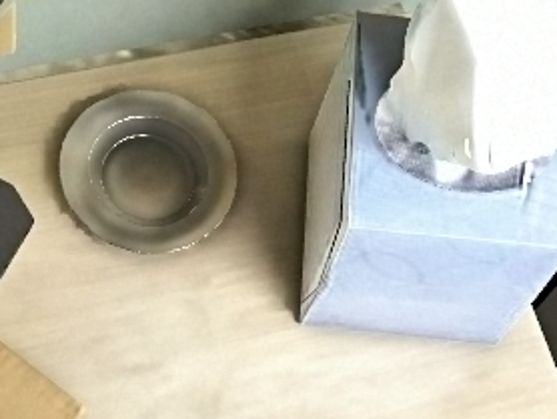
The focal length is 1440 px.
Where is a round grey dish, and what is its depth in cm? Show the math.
Location: (157, 179)
Opposite edges: (60, 172), (236, 172)
Span in pixels = 236 − 60 = 176 px
Real span ≈ 9.6 cm
Depth = focal length × real span / span in pixels = 1440 × 9.6 / 176 = 78.5 cm
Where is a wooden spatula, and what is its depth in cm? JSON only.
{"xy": [1, 401], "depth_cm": 71.6}
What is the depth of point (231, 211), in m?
0.791
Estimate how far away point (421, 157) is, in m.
0.671
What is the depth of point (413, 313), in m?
0.739
